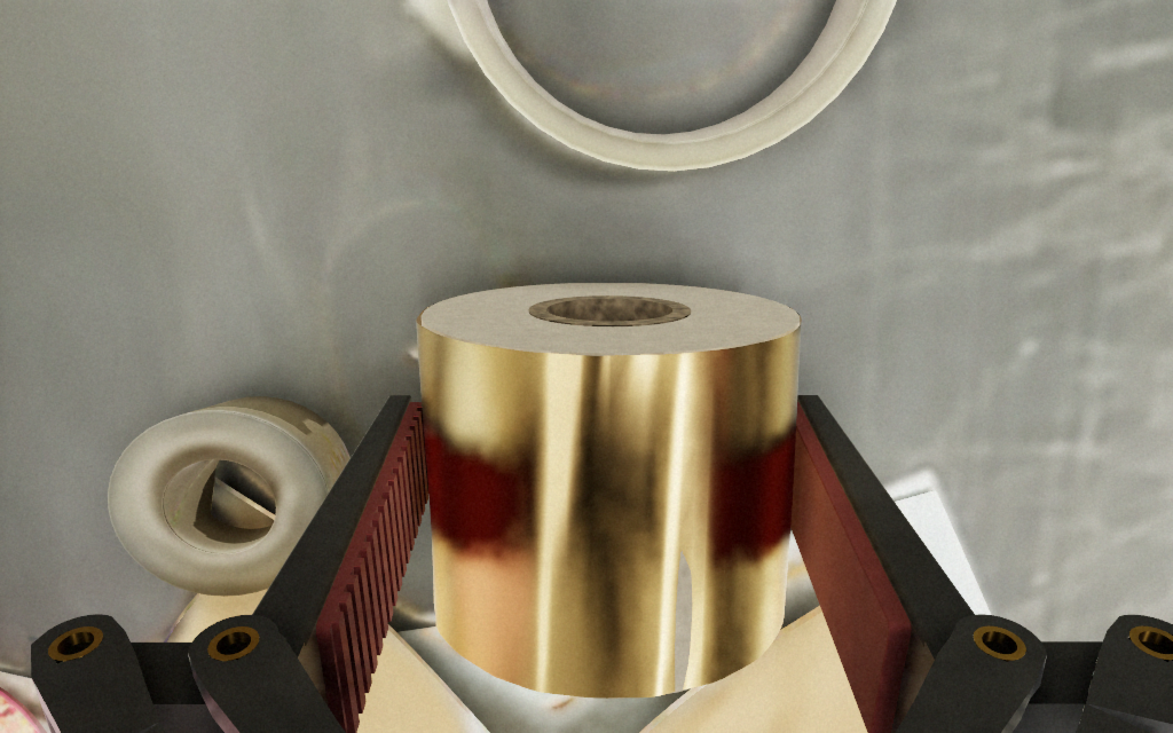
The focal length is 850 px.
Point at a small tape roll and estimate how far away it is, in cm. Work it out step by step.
Position in the image: (152, 479)
Endpoints: (159, 578), (272, 397)
Apparent size = sqrt((272 - 159)^2 + (578 - 397)^2) = 213 px
Actual size ≈ 4.6 cm
Depth = focal length * actual size / apparent size = 850 * 4.6 / 213 = 18.4 cm
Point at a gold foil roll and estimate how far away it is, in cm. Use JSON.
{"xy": [603, 583], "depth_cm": 14.4}
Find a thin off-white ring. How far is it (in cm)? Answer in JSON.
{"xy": [824, 76], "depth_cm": 16.7}
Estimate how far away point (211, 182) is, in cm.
19.8
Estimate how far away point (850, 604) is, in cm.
13.4
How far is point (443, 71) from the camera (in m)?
0.192
